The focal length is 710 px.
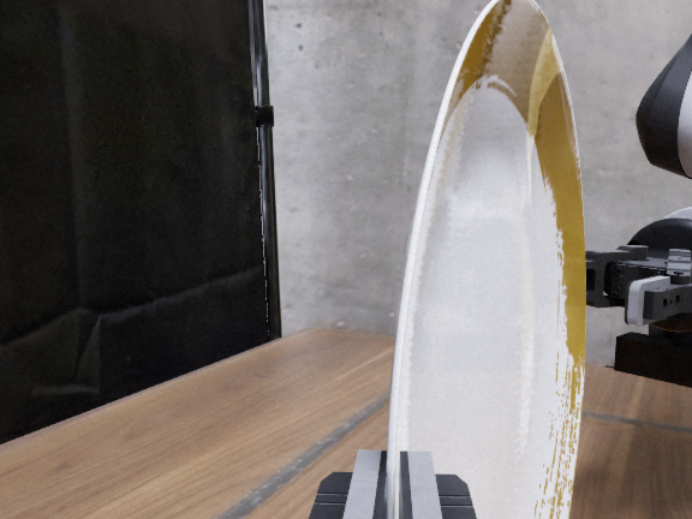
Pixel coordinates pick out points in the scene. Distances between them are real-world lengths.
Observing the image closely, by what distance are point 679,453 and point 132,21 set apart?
0.739 meters

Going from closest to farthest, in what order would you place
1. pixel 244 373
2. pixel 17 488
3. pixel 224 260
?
pixel 17 488 < pixel 244 373 < pixel 224 260

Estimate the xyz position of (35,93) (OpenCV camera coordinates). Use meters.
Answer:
(-0.292, -0.157, 0.682)

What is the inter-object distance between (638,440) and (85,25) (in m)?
0.709

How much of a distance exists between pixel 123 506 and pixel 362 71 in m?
0.764

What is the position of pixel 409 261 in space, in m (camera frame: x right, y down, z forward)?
(0.013, 0.000, 0.143)

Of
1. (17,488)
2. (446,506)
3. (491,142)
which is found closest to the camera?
(446,506)

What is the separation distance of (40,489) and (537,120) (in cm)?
48.6

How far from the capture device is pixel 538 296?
336 mm

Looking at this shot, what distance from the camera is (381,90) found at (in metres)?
1.094

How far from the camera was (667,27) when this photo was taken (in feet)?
2.987

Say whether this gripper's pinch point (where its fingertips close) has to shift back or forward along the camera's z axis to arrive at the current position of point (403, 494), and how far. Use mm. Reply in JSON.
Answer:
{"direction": "back", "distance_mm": 19}

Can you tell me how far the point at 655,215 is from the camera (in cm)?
93.4

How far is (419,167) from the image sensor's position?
3.530 feet

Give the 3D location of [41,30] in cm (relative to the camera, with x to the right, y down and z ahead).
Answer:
(-28.9, -21.8, 68.8)

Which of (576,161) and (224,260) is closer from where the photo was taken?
(576,161)

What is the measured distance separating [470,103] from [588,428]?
0.603 m

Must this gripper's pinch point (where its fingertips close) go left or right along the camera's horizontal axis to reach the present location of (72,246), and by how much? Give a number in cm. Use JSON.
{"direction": "left", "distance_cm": 29.4}

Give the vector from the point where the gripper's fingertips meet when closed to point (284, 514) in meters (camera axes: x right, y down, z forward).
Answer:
(-0.056, 0.140, 0.387)

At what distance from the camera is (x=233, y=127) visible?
102.0 cm

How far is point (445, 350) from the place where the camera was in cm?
21.3

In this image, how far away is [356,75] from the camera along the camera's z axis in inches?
43.71

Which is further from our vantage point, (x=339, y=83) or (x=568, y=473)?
(x=339, y=83)

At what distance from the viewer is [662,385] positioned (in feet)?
2.932

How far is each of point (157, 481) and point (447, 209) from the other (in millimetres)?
463

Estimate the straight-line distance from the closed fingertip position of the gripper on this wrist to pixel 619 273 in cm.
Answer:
31.4

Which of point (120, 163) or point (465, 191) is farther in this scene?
point (120, 163)
